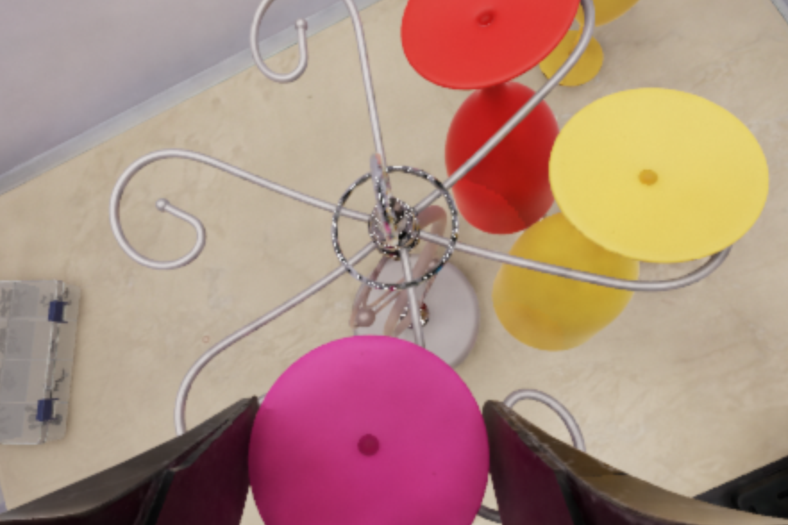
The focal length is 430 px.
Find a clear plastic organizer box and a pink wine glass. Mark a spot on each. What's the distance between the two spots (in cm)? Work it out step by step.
Clear plastic organizer box: at (24, 322), depth ≈ 52.6 cm
Pink wine glass: at (370, 438), depth ≈ 14.2 cm
Offset in the image plane ≈ 42.9 cm
Depth offset = 52.6 - 14.2 = 38.4 cm
Total distance = sqrt(offset in the image plane^2 + depth offset^2) = sqrt(42.9^2 + 38.4^2) = 57.6 cm
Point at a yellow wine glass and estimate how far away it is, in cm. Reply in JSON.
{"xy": [622, 154], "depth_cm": 17.1}
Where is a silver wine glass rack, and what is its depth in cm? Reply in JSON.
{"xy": [424, 315], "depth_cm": 48.0}
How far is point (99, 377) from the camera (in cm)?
54.6
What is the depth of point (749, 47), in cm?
50.7
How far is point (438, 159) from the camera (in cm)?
53.3
